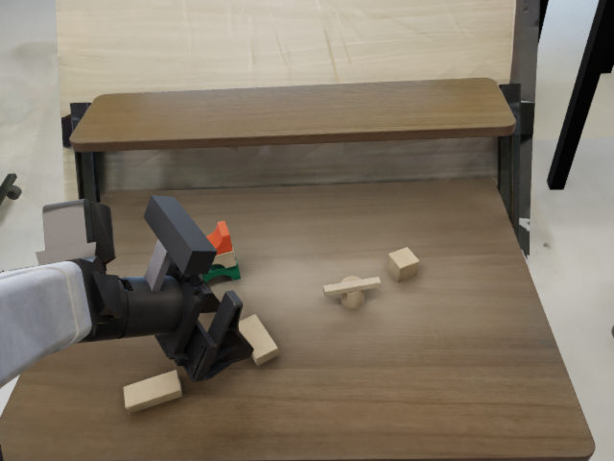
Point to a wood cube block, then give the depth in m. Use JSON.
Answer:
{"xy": [406, 266], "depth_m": 0.707}

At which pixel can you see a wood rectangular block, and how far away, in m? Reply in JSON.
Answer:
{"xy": [148, 389], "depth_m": 0.609}

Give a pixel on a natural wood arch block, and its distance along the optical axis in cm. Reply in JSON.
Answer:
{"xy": [220, 258], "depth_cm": 70.3}

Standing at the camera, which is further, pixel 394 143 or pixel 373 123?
pixel 394 143

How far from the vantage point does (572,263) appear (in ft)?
5.53

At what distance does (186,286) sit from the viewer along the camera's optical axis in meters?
0.53

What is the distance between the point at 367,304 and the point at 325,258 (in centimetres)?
10.0

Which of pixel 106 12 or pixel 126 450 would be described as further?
pixel 106 12

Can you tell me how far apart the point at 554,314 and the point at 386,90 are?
1.01m

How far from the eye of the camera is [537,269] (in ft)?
5.49

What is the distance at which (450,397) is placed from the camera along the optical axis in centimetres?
59.8

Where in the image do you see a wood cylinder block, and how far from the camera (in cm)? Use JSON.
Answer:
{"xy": [354, 302], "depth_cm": 68.7}

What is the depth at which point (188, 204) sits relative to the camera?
0.87m

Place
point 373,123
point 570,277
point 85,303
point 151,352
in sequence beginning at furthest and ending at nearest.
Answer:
point 570,277
point 373,123
point 151,352
point 85,303

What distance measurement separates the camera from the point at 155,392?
60.6cm

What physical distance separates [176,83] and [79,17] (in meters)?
0.19

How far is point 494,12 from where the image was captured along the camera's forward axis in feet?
2.79

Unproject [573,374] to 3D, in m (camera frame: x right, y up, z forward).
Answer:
(0.677, -0.365, 1.402)

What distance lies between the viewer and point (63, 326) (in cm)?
35.5

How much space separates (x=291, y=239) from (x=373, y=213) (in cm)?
13.3

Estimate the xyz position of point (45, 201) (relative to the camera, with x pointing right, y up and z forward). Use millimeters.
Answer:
(-973, 109, 2053)
